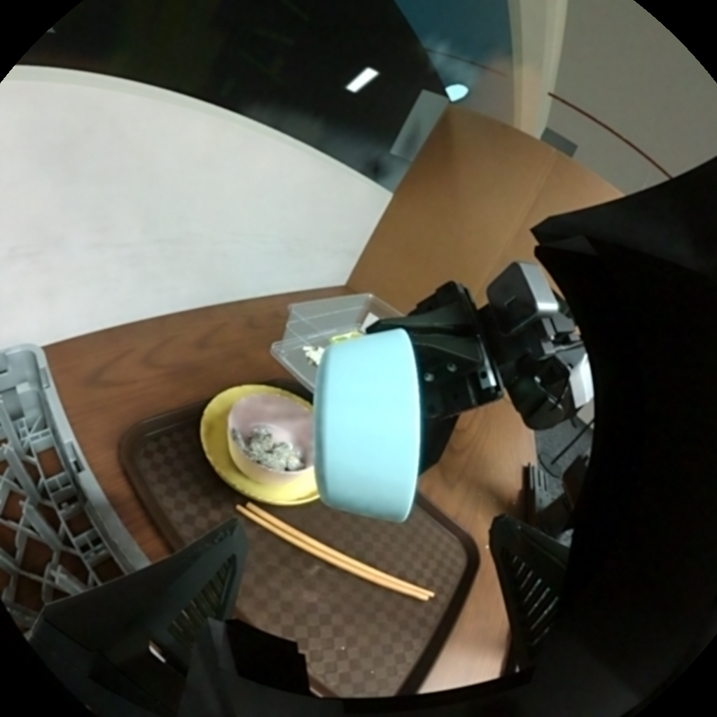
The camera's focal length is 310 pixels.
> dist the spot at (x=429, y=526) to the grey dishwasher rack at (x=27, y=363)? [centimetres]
51.8cm
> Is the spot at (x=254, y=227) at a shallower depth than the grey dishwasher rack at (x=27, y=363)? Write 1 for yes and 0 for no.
0
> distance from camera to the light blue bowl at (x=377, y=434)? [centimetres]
13.4cm
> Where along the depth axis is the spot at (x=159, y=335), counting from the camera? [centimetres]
43.8cm
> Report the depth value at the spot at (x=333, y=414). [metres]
0.140m
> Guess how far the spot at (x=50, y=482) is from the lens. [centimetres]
17.3cm
